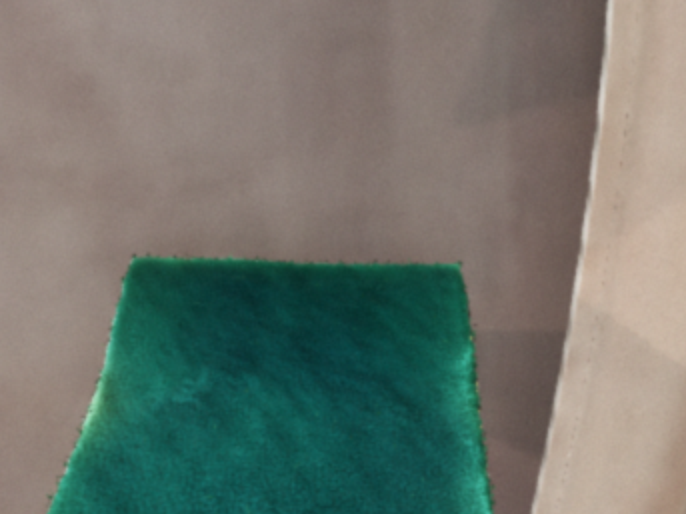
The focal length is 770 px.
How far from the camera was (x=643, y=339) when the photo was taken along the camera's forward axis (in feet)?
0.635

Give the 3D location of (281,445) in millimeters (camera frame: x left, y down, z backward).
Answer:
(10, 29, -117)

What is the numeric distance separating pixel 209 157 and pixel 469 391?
0.095 metres

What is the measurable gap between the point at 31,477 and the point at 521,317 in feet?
0.506

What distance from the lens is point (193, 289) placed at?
0.148 metres

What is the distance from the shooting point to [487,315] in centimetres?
22.3

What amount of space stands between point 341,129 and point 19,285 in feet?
0.307

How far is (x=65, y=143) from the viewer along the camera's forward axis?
180 millimetres

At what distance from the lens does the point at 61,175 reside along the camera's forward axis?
0.182m

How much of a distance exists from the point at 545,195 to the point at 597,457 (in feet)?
0.250

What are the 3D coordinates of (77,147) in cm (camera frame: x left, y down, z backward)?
(6.5, -2.7, -18.1)

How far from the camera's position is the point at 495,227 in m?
0.213

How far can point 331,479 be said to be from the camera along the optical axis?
112mm

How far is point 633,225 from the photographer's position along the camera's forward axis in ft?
0.592

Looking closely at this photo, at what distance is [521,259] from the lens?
21.9cm

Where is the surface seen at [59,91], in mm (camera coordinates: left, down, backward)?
(69, -40, -175)
